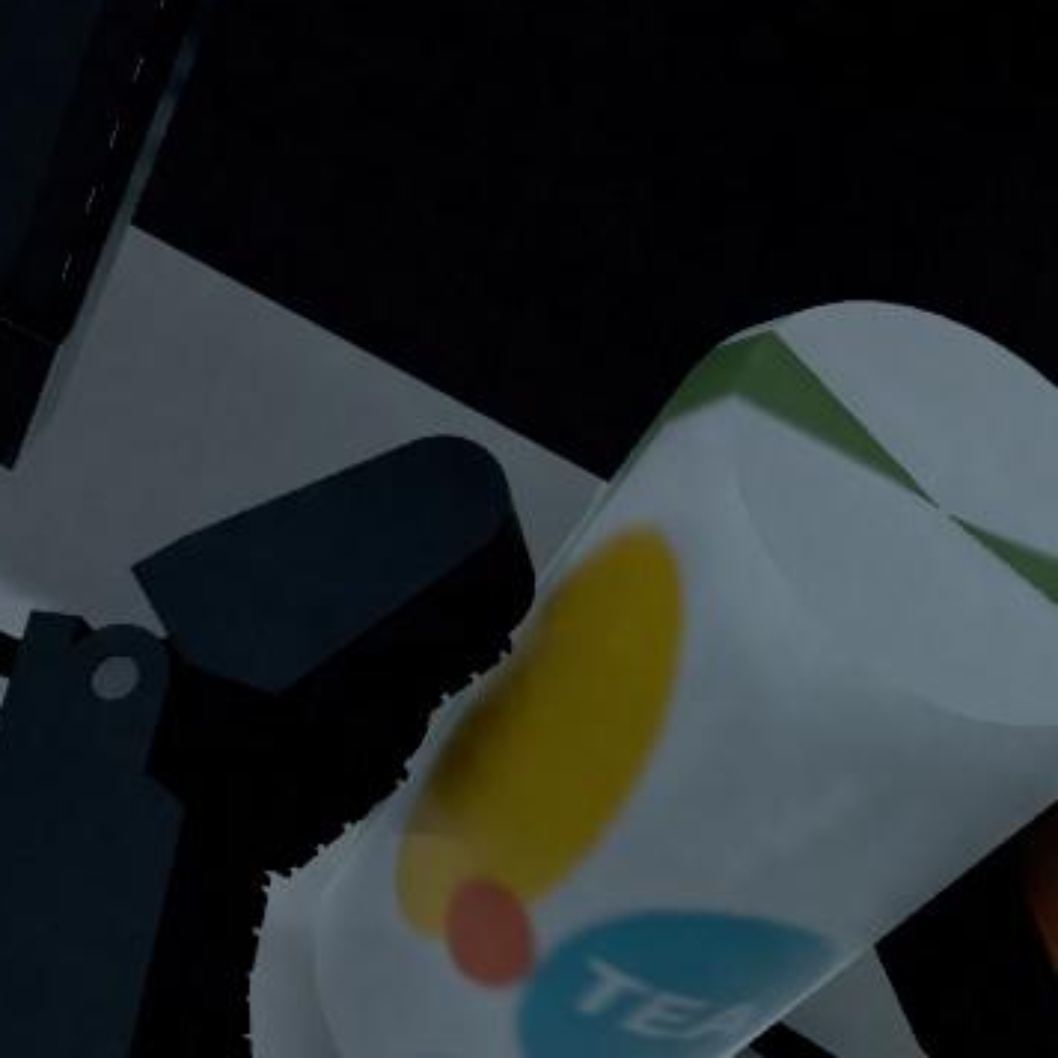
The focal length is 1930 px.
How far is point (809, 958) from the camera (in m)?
0.191
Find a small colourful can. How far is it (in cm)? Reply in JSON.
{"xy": [693, 711], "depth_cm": 16.8}
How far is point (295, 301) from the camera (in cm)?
32.3
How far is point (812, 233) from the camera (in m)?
0.290
